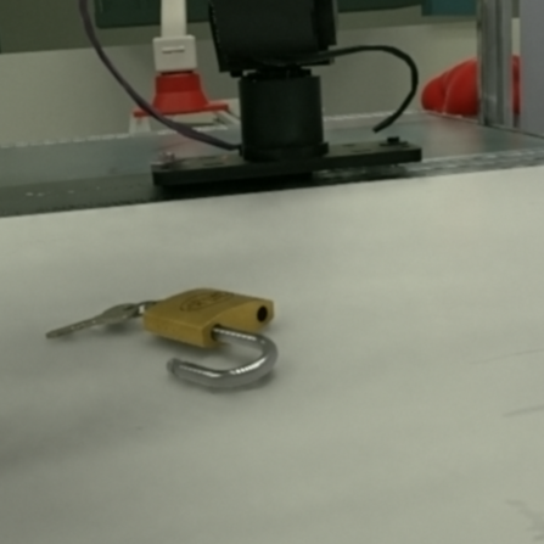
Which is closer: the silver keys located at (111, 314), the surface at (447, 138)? silver keys located at (111, 314)
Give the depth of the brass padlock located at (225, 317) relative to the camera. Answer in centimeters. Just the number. 28.7
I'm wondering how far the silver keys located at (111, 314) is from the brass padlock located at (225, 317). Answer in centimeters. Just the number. 5.3
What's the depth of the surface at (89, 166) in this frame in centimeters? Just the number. 80.1
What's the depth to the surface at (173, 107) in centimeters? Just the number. 136.5
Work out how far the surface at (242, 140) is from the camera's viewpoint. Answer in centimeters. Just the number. 61.4
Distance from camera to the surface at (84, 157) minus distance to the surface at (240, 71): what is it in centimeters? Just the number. 27.8
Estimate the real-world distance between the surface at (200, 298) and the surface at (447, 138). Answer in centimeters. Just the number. 57.0
